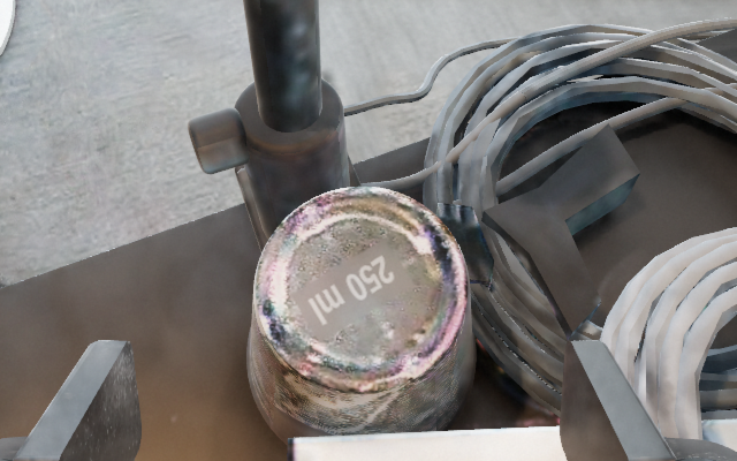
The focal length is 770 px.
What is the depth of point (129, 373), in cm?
13.6
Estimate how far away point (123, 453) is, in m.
0.133
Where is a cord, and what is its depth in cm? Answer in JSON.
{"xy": [552, 82], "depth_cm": 30.0}
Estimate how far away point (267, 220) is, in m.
0.261
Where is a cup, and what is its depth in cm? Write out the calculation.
Position in the image: (381, 327)
Edge pixels: (251, 322), (470, 302)
Apparent span = √((470 − 251)² + (322 − 302)²) = 220 px
Physical span ≈ 5.6 cm
Depth = focal length × physical span / apparent span = 770 × 5.6 / 220 = 19.6 cm
